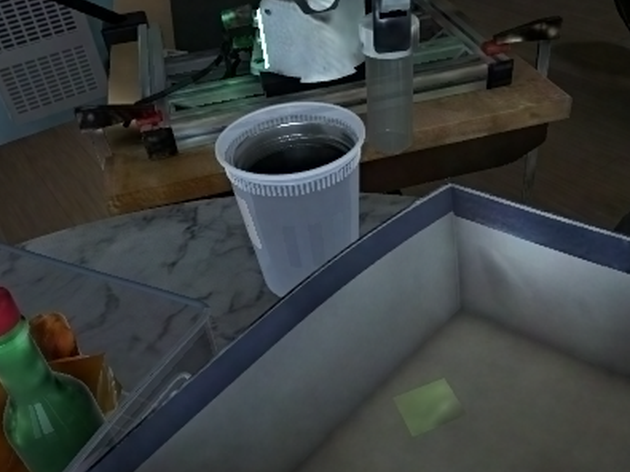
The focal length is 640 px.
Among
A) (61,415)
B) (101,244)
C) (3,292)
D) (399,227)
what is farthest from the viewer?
(101,244)

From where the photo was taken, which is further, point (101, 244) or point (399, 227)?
point (101, 244)

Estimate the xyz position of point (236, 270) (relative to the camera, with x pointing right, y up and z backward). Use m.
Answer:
(-0.071, -0.032, -0.587)

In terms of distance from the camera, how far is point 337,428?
433 mm

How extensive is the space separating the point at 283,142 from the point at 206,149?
0.322 m

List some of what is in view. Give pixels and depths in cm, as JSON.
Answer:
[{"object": "green bottle", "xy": [42, 423], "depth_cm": 33.4}]

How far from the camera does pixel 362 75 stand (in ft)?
2.800

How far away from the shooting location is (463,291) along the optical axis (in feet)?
1.630

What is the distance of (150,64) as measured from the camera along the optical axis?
1.005 m

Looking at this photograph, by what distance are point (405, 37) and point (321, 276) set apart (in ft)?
0.491

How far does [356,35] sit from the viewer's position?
0.838 metres

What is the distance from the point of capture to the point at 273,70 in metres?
0.860

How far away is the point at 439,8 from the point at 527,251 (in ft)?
2.381

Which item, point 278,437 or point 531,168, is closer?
point 278,437

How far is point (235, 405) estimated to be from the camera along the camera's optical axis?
0.358 metres

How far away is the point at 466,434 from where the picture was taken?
41.3 cm

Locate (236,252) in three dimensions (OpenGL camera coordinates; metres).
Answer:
(-0.074, -0.016, -0.608)

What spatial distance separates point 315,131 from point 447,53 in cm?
46.6
